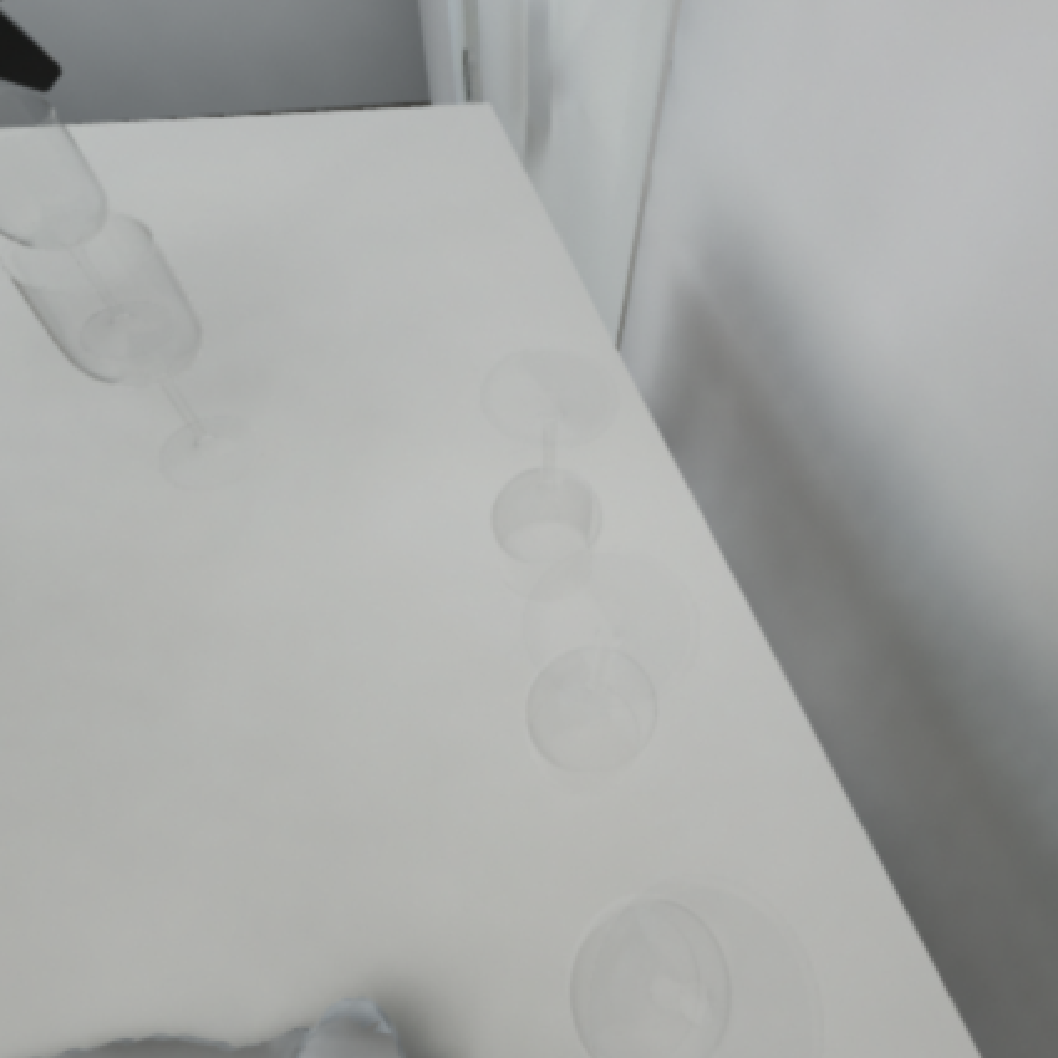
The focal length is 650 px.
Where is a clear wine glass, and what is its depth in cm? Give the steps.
Position in the image: (140, 312)
Opposite edges: (94, 379), (198, 308)
Size in the image = sqrt((198 - 94)**2 + (379 - 308)**2) = 126 px
Real size ~ 5.4 cm
Depth = focal length * real size / size in the image = 650 * 5.4 / 126 = 27.9 cm
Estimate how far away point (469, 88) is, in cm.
96.4
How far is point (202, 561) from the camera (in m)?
0.34
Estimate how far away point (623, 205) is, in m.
0.83
